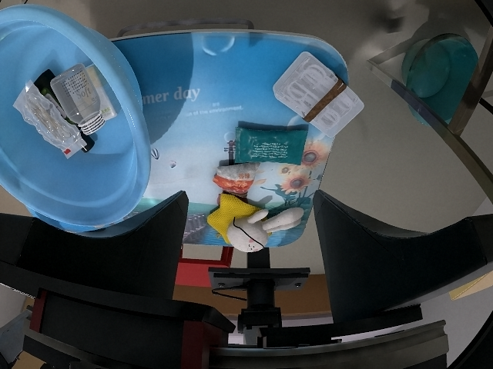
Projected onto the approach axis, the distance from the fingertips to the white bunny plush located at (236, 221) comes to 3.7in.
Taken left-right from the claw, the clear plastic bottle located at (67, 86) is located 6.8in left.
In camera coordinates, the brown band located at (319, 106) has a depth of 9.2in.
